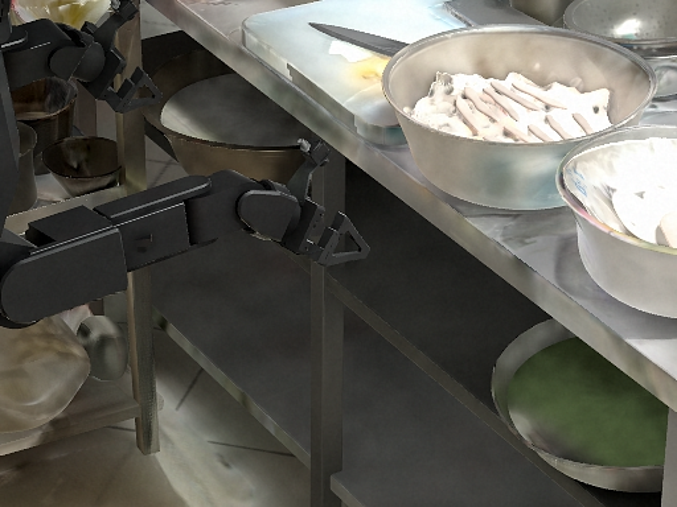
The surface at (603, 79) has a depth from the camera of 12.0 ft.
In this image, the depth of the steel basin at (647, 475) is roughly 11.2 ft.
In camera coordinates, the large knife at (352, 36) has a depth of 12.7 ft.
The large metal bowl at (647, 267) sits 10.5 ft from the camera.
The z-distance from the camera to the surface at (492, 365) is 12.3 ft.
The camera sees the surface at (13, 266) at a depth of 10.3 ft.
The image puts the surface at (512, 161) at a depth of 11.2 ft.
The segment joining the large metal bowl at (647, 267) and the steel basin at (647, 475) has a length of 1.1 ft.
